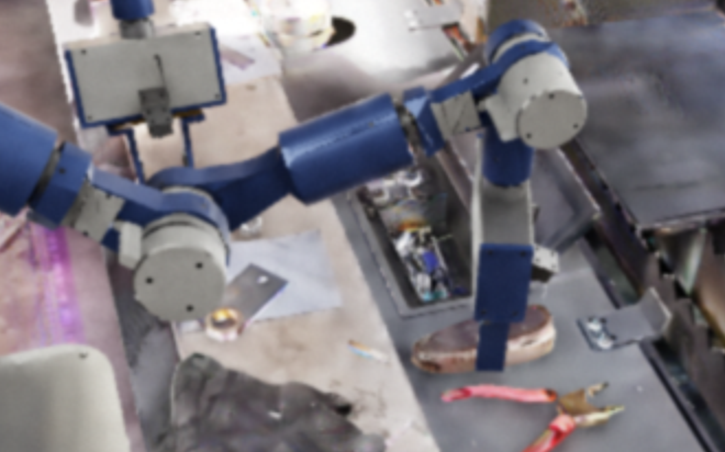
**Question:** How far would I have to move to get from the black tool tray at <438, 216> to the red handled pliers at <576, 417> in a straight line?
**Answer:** Measured in 3D, the distance from the black tool tray at <438, 216> to the red handled pliers at <576, 417> is 44.6cm.

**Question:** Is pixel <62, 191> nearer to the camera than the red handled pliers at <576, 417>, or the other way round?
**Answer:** Between the red handled pliers at <576, 417> and pixel <62, 191>, the one that comes first in depth is pixel <62, 191>.

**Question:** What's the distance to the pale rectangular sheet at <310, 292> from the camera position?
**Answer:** The distance from the camera to the pale rectangular sheet at <310, 292> is 127.4cm.

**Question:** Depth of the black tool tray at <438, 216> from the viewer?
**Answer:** The depth of the black tool tray at <438, 216> is 152.7cm.

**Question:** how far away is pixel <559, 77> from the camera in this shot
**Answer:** In this image, the depth of pixel <559, 77> is roughly 85.1cm.

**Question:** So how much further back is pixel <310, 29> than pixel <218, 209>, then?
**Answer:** The depth gap between pixel <218, 209> and the farther pixel <310, 29> is 78.4cm.

